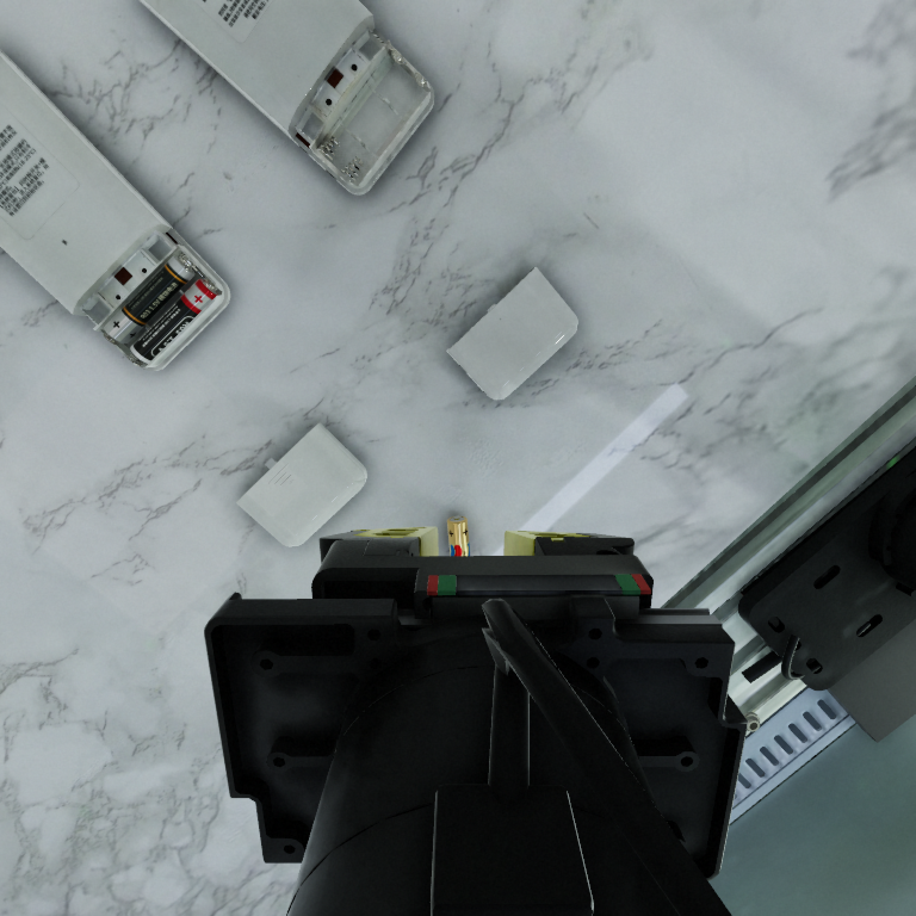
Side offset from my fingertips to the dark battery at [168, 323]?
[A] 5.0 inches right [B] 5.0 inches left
B
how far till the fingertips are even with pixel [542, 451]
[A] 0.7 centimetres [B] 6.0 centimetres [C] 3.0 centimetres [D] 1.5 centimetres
B
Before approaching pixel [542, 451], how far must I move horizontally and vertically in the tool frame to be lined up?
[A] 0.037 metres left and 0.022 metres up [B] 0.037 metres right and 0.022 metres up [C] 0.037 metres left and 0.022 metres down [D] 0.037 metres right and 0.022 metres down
B
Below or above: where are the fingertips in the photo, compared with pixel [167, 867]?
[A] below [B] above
B
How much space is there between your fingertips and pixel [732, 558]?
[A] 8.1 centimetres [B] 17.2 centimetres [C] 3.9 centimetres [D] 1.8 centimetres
B
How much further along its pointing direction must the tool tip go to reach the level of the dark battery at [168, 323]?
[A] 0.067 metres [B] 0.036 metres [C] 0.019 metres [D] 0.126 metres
B
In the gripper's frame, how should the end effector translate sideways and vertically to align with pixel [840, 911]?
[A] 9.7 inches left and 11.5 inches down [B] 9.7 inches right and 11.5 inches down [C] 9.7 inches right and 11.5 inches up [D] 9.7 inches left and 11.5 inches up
B
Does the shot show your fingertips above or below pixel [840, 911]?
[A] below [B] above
B
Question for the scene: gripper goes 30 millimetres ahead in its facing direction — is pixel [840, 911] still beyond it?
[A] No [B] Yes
B
